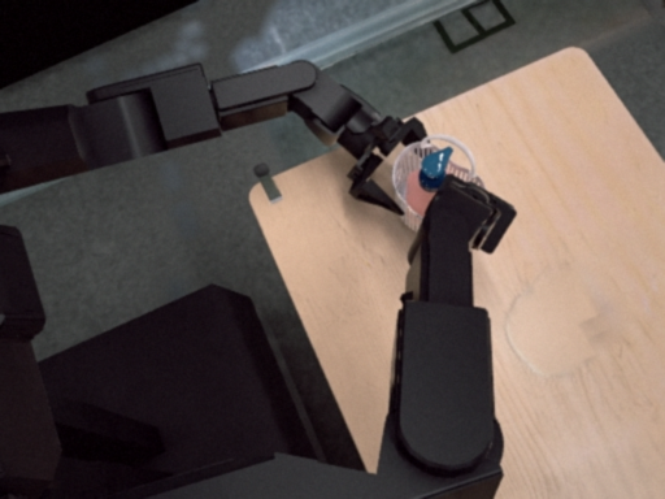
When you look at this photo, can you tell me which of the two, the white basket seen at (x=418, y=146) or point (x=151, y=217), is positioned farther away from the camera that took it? point (x=151, y=217)
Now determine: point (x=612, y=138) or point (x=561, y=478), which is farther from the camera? point (x=612, y=138)
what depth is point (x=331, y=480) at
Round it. approximately 0.6 metres
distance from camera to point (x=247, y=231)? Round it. approximately 1.8 metres
